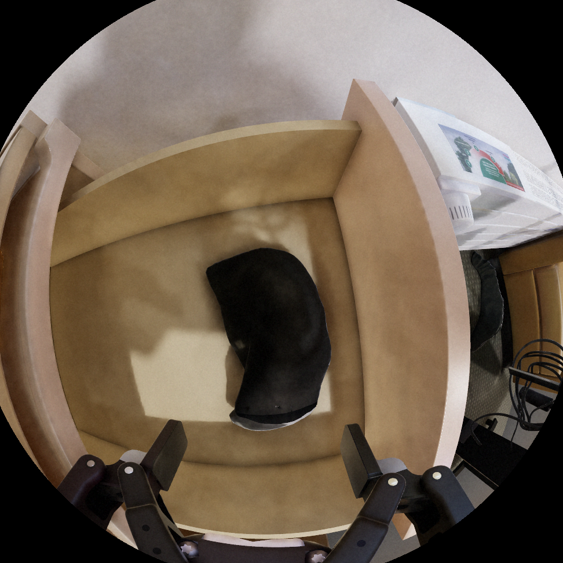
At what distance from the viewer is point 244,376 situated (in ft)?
0.528

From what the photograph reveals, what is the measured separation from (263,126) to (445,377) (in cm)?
18.5

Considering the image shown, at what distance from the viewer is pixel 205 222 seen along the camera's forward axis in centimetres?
21.9

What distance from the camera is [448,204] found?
16.8 centimetres

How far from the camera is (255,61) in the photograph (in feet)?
0.412

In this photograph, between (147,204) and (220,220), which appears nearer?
(147,204)

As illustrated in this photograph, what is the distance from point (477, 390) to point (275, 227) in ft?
4.480

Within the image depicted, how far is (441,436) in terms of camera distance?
0.227 ft

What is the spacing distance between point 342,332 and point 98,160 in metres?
0.420

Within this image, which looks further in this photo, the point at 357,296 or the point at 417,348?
the point at 357,296

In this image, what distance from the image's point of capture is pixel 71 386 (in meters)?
0.192

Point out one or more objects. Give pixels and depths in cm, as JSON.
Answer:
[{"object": "black sock", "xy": [276, 332], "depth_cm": 15.6}, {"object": "dark crumpled cloth", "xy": [491, 299], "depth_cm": 68.6}]

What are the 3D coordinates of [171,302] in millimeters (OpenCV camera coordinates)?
(-121, 23, 209)

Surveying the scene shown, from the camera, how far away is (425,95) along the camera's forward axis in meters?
0.149

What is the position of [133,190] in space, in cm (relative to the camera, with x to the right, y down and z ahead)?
(-12.6, -7.8, 13.6)

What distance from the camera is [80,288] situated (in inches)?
8.29

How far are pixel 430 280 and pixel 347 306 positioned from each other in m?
0.124

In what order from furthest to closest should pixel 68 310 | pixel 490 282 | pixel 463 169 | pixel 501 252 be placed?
pixel 501 252 > pixel 490 282 > pixel 68 310 > pixel 463 169
